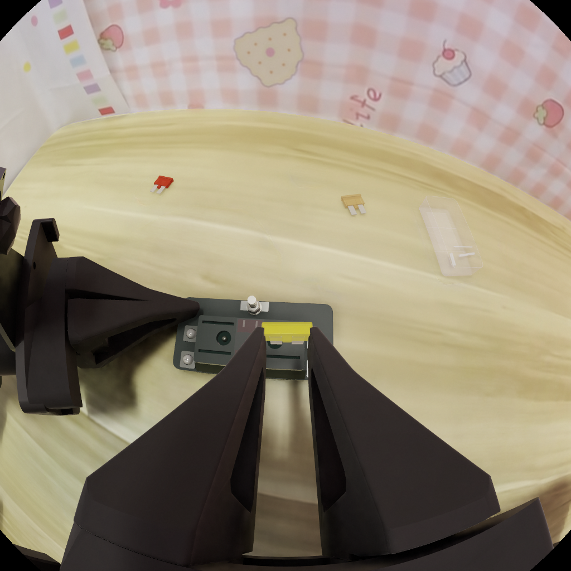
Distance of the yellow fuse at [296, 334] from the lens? 89 millimetres
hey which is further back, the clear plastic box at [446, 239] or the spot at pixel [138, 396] the clear plastic box at [446, 239]
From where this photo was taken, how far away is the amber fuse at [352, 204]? 199 millimetres
